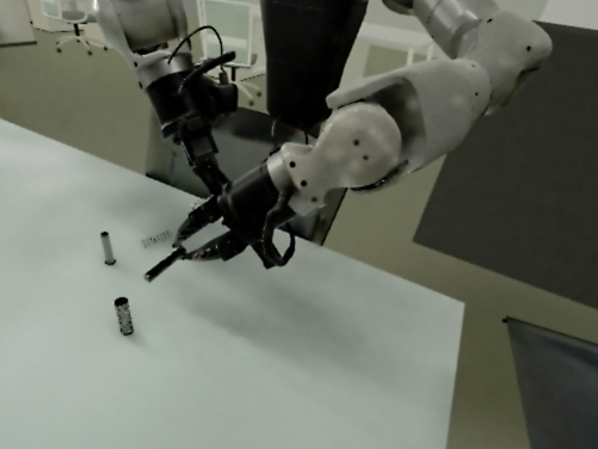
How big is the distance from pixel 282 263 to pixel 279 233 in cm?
30.2

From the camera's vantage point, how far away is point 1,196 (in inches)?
26.42

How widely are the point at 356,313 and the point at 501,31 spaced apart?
0.427m

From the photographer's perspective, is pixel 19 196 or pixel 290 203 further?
pixel 19 196

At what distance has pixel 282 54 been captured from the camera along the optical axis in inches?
31.64

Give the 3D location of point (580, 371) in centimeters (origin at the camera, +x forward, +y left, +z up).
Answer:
(35.2, -26.6, -14.1)

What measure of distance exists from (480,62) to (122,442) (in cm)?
58.6

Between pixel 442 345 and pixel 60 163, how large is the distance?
861 mm

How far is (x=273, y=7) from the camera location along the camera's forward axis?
2.491ft

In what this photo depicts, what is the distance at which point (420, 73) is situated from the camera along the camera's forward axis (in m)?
0.369

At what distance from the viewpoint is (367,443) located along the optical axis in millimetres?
398

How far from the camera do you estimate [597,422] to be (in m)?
0.307

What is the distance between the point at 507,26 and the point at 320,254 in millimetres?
426

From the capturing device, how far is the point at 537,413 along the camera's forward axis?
306 millimetres

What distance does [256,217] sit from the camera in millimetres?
385

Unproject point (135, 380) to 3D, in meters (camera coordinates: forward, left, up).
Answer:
(0.416, 0.195, -0.186)

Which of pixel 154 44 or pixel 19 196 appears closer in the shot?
pixel 154 44

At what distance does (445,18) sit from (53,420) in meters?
0.748

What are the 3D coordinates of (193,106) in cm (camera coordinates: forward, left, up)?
(46.2, 13.6, 15.0)

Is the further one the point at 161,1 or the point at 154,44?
the point at 154,44

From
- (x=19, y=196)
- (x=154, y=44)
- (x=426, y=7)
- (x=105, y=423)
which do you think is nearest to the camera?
(x=105, y=423)

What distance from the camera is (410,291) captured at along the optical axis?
0.613 metres

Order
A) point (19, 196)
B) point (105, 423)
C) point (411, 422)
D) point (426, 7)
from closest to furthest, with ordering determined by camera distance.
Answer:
point (105, 423) < point (411, 422) < point (426, 7) < point (19, 196)
